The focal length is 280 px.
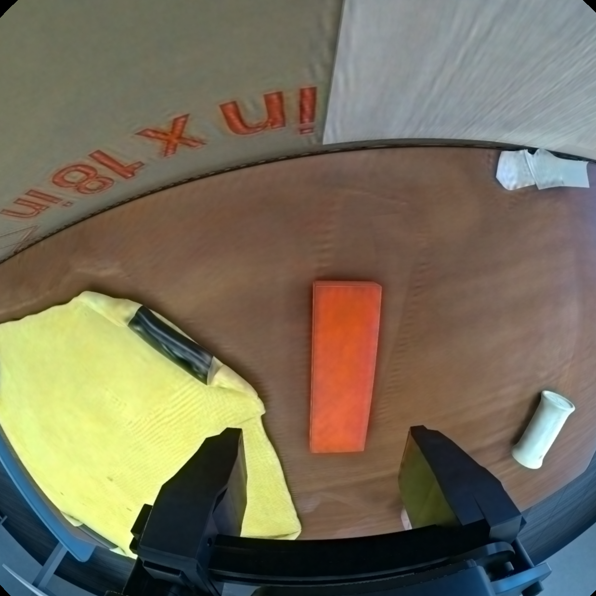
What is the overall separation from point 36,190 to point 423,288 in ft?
0.596

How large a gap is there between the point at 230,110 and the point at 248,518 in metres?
0.234

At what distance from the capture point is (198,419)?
141 mm

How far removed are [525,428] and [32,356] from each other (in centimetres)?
36.2

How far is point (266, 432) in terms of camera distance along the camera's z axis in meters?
0.144

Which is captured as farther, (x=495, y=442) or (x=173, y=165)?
(x=495, y=442)

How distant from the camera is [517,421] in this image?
14.6cm

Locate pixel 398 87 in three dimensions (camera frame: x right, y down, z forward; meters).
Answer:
(0.032, -0.067, 0.069)

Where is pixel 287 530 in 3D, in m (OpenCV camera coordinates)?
(-0.008, 0.172, 0.162)

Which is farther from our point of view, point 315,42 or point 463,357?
point 463,357

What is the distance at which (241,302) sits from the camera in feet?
0.427

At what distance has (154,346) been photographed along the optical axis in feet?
0.419

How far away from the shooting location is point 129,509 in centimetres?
16.4

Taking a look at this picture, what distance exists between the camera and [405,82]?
66mm

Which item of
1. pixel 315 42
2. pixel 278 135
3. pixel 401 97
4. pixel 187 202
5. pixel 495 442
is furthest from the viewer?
pixel 495 442

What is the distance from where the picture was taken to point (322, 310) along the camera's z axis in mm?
117

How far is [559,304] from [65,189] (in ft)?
0.911
